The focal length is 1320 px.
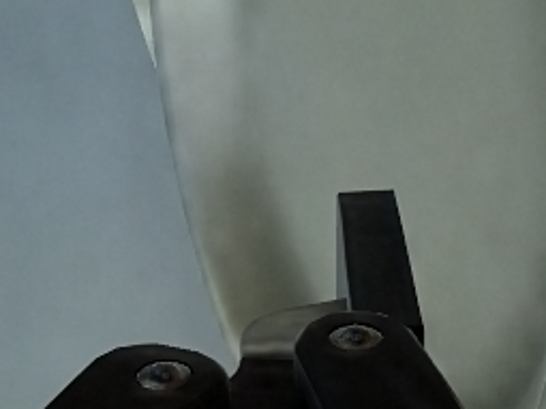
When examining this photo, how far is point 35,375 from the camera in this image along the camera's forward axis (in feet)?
1.637

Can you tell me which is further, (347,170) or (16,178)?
(16,178)

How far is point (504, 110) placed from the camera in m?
0.241

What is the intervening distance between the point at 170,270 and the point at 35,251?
0.055 meters

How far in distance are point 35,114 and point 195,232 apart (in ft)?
0.557

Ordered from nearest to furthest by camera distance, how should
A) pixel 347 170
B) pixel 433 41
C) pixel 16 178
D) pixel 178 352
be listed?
pixel 178 352 → pixel 433 41 → pixel 347 170 → pixel 16 178

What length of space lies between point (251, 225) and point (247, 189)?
0.034 feet

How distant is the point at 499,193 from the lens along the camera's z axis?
247mm

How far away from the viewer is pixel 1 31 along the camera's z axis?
528 millimetres

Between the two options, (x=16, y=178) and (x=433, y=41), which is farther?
(x=16, y=178)

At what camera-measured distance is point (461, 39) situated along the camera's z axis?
251 mm

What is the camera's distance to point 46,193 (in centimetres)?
51.8

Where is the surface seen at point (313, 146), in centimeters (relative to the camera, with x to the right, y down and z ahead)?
(1.0, -1.4, 32.8)

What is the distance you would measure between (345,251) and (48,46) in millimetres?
402

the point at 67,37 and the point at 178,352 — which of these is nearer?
the point at 178,352

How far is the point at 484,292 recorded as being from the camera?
25.9 centimetres

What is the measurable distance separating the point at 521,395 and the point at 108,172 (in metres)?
0.306

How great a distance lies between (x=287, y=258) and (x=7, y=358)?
182 mm

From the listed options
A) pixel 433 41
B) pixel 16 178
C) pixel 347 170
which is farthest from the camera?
pixel 16 178

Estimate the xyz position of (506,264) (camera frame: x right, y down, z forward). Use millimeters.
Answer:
(44, 11, 250)

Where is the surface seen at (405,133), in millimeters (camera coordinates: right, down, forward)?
(28, -15, 279)

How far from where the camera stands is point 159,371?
0.120 meters

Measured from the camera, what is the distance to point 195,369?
0.398ft
